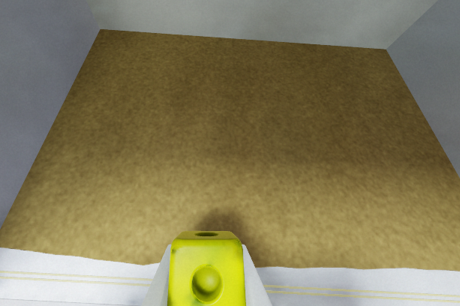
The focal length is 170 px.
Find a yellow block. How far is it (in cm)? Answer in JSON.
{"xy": [199, 299], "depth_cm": 7.6}
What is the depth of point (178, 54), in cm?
25.4
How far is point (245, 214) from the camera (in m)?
0.165
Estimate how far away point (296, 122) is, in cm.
21.1
